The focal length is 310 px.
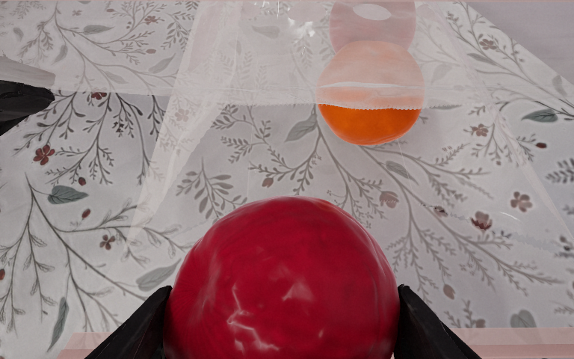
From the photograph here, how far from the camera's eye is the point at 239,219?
0.089 metres

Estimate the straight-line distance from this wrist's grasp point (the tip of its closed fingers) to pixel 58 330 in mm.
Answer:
211

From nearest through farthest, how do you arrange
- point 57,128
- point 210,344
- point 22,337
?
point 210,344, point 22,337, point 57,128

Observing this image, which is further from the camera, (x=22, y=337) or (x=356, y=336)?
(x=22, y=337)

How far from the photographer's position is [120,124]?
288mm

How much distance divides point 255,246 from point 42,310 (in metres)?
0.239

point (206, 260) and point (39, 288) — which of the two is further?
point (39, 288)

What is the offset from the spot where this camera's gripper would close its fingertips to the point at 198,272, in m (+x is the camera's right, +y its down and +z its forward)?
(-0.024, -0.012, -0.014)

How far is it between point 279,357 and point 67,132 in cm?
30.8

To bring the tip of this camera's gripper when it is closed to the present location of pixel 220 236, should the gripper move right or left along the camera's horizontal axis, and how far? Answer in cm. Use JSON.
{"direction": "left", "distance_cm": 1.8}

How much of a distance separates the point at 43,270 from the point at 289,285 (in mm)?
253

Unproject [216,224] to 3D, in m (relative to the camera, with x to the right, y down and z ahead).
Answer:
(-0.022, 0.014, 0.094)

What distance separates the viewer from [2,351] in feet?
0.703

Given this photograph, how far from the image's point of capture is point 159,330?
3.45 inches

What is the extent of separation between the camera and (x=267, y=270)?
7.4 centimetres

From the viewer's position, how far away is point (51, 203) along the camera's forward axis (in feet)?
0.846

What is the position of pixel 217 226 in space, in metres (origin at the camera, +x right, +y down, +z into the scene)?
(-0.021, 0.014, 0.092)

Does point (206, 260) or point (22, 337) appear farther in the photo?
point (22, 337)

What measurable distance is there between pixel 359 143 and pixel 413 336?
0.163 metres

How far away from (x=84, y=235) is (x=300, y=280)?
0.241m

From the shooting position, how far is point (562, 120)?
11.18 inches

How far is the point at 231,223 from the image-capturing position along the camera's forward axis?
0.089 m

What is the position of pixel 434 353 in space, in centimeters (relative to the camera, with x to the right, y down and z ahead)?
(3.5, 4.1, 7.2)

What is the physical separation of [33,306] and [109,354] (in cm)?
21.8

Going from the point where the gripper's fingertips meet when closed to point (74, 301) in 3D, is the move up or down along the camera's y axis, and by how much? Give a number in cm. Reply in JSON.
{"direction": "down", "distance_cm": 5.1}

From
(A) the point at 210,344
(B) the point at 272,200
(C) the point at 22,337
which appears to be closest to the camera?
(A) the point at 210,344

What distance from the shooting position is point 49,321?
222 mm
